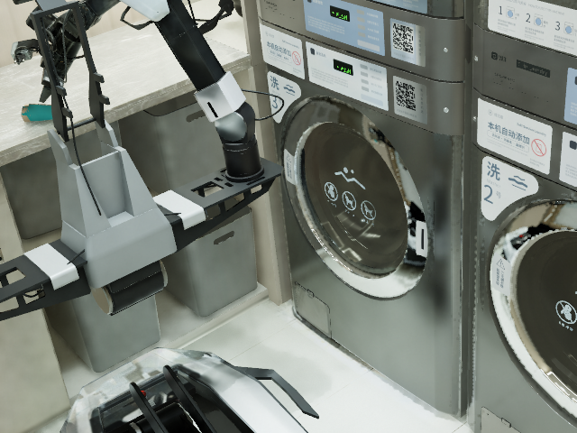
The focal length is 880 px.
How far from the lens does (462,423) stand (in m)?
2.337

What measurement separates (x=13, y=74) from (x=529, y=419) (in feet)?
5.345

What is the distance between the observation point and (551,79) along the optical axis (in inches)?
62.78

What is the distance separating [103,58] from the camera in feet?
8.101

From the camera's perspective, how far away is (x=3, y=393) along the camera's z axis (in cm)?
232.7

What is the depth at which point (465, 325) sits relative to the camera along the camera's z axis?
2.171 meters

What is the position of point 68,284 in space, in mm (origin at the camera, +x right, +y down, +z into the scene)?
(-444, 137, 1767)

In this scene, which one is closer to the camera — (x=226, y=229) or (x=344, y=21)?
(x=344, y=21)

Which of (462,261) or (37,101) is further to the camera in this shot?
(37,101)

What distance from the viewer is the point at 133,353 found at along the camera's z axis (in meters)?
2.623

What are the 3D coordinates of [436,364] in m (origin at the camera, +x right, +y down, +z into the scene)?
(0.382, 0.382, 2.258)

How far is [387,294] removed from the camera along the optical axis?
230.2cm

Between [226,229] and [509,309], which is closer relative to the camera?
[509,309]

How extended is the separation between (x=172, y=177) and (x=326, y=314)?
605mm

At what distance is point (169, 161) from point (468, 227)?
896mm

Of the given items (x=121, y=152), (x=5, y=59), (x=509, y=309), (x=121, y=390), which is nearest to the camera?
(x=121, y=152)

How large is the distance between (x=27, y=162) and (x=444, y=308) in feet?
3.838

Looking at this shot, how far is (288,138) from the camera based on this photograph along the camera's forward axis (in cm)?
238.5

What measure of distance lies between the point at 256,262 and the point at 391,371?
2.062 ft

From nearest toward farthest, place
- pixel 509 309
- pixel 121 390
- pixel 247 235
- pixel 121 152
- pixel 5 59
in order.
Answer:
pixel 121 152 < pixel 509 309 < pixel 121 390 < pixel 5 59 < pixel 247 235

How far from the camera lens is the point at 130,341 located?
2592 millimetres

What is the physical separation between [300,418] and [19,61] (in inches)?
46.93

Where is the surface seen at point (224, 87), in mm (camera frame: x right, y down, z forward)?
(-136, -277, 1877)
